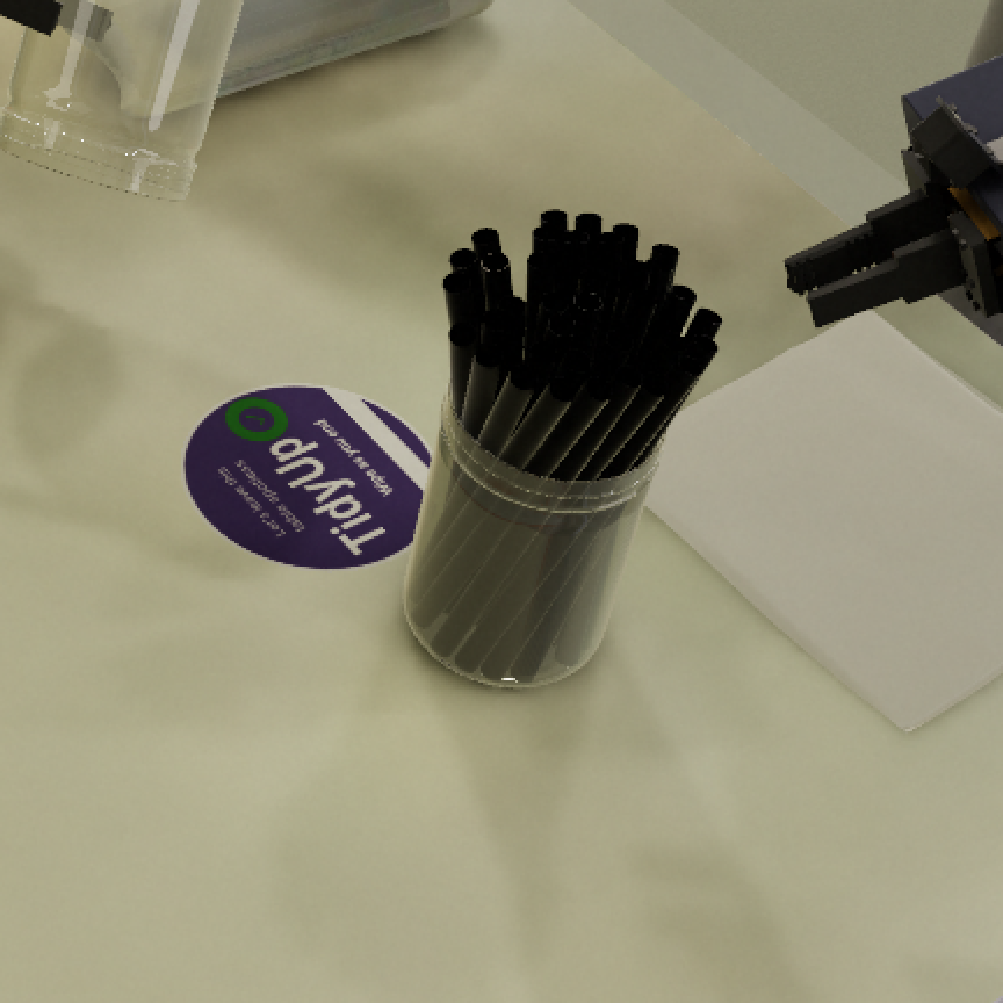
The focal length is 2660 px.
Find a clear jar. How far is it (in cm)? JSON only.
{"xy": [514, 602], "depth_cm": 113.8}
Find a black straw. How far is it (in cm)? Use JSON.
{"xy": [553, 398], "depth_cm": 103.9}
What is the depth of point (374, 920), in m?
1.084
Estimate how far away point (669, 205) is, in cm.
144.9
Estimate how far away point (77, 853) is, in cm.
108.5
